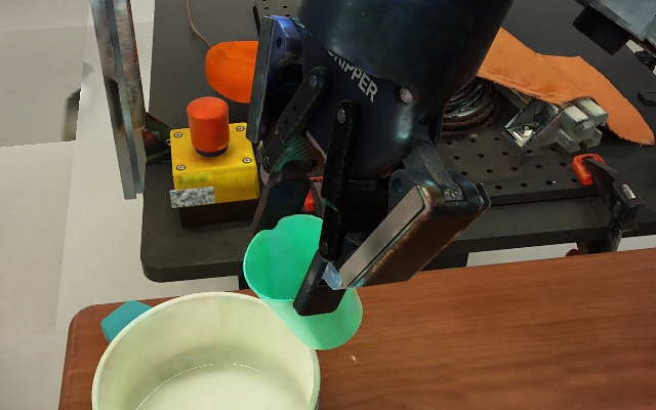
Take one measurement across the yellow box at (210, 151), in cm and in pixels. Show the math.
Real size ≈ 11.3 cm
Opposite edges: (204, 97), (218, 223)
Size in the image = √((218 - 204)² + (223 - 97)²) = 127 px
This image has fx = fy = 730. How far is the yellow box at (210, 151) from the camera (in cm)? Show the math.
Depth = focal length · real size / size in the image = 730 · 11.3 / 127 = 65.0 cm
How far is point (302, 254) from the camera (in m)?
0.383
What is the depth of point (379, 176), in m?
0.295
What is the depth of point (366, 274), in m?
0.281
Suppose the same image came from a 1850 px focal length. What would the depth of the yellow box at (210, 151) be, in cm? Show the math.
Depth = focal length · real size / size in the image = 1850 · 11.3 / 127 = 164.6 cm
